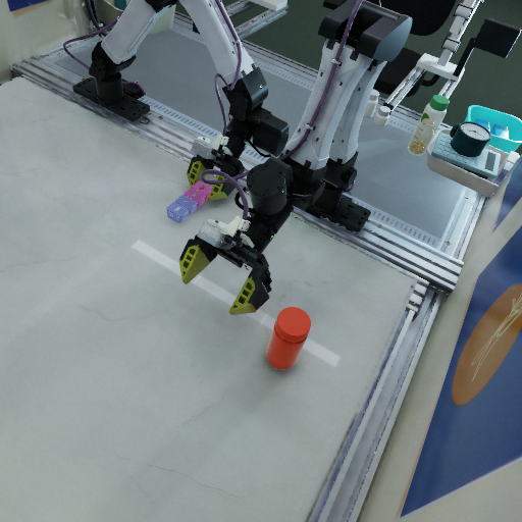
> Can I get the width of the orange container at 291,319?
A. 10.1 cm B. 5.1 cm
B.
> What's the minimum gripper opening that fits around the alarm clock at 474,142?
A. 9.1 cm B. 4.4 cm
A.
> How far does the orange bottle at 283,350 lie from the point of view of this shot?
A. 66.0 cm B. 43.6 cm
A.
